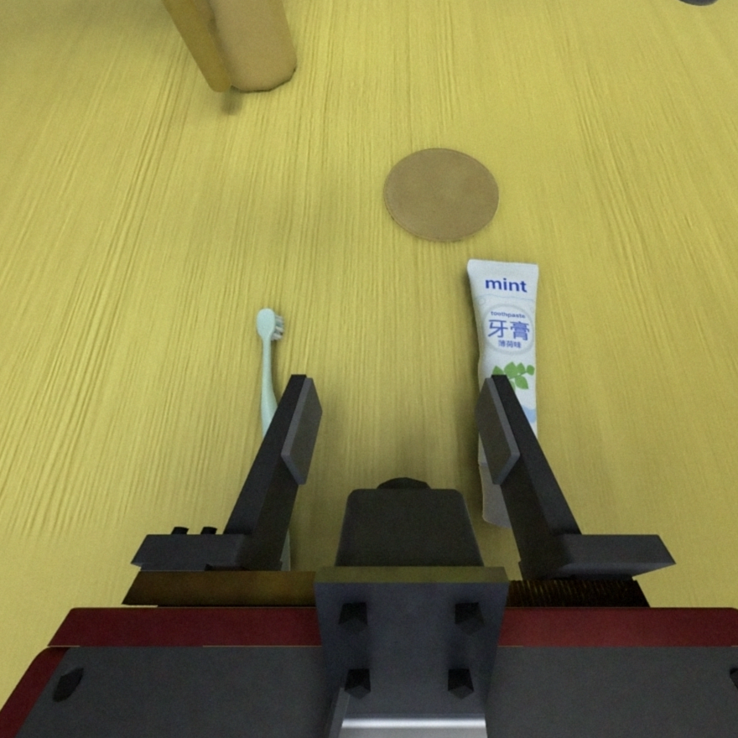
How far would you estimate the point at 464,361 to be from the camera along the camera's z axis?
187 mm

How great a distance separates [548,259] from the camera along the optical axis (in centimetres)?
19.5

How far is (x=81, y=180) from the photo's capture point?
9.70 inches

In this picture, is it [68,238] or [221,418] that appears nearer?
[221,418]

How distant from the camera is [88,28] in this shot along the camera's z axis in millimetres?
289

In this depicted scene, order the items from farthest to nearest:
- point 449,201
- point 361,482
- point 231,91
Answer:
point 231,91, point 449,201, point 361,482

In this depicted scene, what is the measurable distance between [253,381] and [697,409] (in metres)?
0.308

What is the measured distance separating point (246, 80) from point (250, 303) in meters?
0.230

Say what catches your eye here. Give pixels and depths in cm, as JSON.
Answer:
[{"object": "light green toothbrush", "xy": [267, 321], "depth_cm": 18.9}, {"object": "round brown coaster", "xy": [428, 196], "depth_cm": 21.1}, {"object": "beige cup", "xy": [249, 22], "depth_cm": 20.5}]

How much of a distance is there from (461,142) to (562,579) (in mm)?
312

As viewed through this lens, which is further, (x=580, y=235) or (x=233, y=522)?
(x=580, y=235)

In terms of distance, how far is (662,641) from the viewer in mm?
55

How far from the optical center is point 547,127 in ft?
0.715

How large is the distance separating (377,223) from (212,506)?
0.763ft

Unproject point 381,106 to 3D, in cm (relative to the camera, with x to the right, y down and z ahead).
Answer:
(1.5, -26.0, 23.8)

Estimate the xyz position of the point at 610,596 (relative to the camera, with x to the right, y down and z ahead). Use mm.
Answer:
(67, 61, 73)

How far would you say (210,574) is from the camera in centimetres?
7.6

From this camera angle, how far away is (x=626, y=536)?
0.228 ft
